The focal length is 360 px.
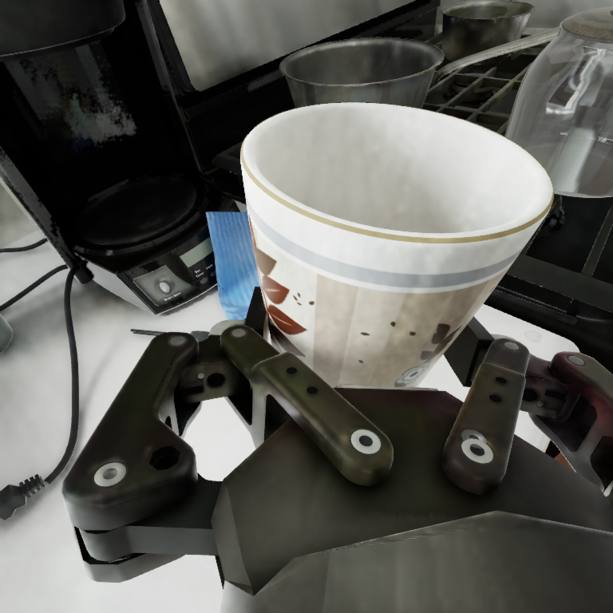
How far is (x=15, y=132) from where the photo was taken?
351mm

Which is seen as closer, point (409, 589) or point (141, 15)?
point (409, 589)

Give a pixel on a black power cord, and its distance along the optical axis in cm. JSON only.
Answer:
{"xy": [10, 502], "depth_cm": 23.8}

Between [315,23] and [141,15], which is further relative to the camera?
[315,23]

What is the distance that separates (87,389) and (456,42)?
31.05 inches

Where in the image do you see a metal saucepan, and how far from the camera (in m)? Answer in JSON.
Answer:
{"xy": [339, 68], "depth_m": 0.522}

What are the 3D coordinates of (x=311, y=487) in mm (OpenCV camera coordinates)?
(1, 35, 71)

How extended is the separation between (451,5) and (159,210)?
2.291 ft

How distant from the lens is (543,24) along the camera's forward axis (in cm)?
80.1

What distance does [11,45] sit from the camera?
0.254m

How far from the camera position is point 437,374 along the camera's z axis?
291mm

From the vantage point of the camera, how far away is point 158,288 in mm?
356

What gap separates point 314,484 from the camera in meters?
0.071

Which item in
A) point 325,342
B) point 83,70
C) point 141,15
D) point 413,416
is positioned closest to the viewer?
point 413,416

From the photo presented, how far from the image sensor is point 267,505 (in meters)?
0.067

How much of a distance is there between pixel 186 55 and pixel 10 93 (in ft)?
0.642

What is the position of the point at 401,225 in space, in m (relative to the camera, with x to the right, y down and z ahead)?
(0.043, -0.036, 0.161)

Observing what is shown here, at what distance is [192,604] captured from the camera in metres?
0.208

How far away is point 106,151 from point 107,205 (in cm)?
6.9
